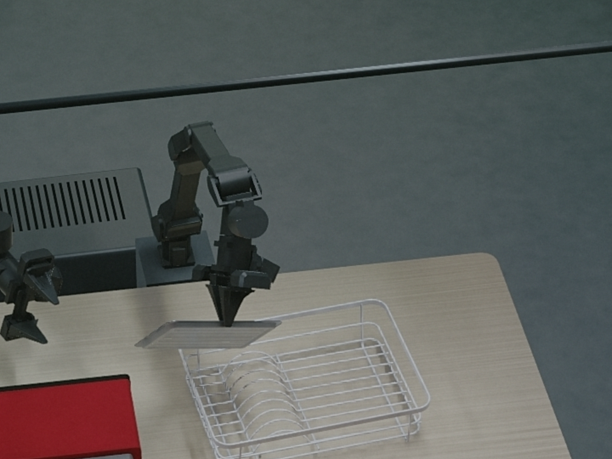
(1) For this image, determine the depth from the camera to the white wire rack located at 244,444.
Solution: About 4.43 m from the camera.
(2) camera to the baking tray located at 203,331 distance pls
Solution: About 4.43 m from the camera.
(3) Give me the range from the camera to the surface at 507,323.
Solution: About 4.83 m from the camera.
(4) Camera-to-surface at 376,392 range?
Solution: I'd say 4.68 m.
